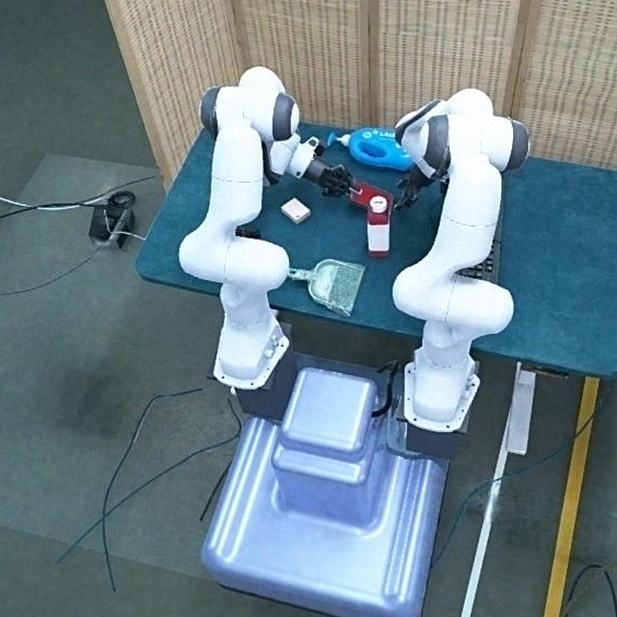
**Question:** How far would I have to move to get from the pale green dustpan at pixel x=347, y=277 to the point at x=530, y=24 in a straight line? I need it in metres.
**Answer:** 0.93

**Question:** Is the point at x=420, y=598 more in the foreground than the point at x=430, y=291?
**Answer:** no

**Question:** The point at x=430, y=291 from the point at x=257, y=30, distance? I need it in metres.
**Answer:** 1.49

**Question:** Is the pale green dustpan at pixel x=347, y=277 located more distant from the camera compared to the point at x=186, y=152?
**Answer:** no

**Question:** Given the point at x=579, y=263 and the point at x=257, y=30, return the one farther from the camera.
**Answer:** point at x=257, y=30

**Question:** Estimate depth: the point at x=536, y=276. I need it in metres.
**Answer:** 2.01

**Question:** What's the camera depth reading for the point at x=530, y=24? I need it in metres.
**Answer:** 2.17

